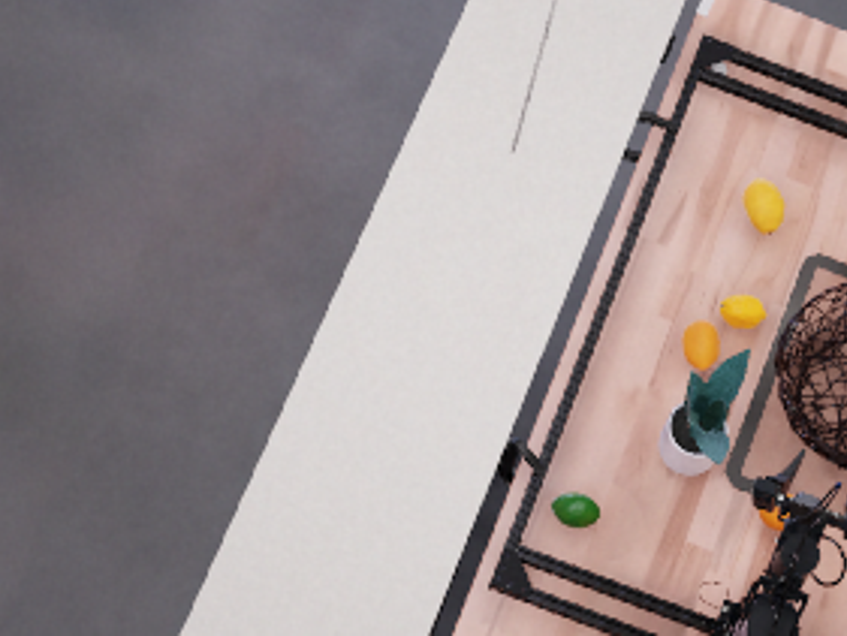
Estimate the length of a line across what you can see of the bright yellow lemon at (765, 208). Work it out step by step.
Physical span ~ 9.1 cm
Edge pixels: (752, 180), (777, 232)
Apparent span = sqrt((777 - 752)**2 + (232 - 180)**2) = 58 px
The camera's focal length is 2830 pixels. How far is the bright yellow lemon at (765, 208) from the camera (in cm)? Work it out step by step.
Distance from the camera = focal length * physical span / apparent span = 2830 * 9.1 / 58 = 444.0 cm
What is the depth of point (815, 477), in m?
4.33
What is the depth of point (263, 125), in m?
5.35
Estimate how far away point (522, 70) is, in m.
2.50
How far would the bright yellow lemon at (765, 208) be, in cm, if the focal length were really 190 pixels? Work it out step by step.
Distance from the camera = focal length * physical span / apparent span = 190 * 9.1 / 58 = 29.8 cm
